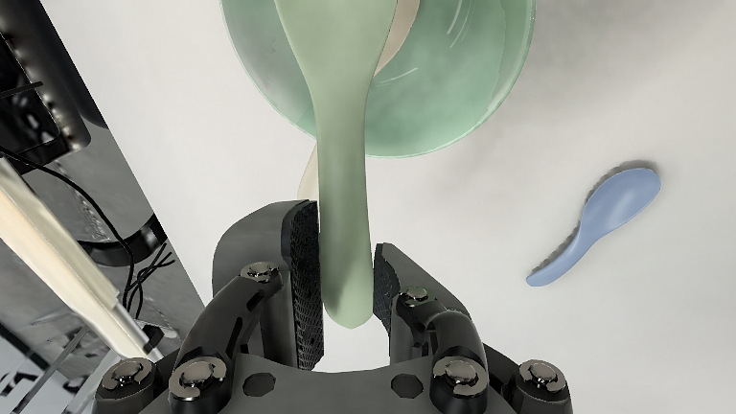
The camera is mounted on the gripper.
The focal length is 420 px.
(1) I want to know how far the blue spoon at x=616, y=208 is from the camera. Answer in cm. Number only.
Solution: 31.2
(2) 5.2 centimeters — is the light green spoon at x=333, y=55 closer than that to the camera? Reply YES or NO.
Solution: NO
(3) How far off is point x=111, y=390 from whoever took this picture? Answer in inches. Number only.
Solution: 3.2
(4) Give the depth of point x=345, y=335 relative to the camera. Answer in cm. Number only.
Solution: 56.8
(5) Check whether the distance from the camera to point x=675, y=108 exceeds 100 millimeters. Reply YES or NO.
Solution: YES
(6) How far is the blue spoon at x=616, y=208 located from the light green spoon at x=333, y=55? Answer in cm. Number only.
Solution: 27.7
